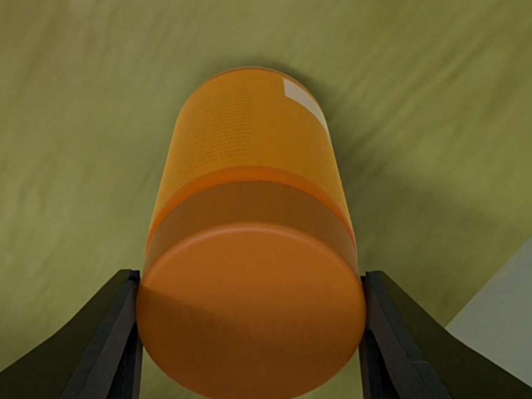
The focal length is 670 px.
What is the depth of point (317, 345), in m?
0.15
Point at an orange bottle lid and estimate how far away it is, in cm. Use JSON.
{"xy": [237, 312], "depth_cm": 14.3}
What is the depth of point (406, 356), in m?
0.11
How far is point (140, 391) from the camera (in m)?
0.35
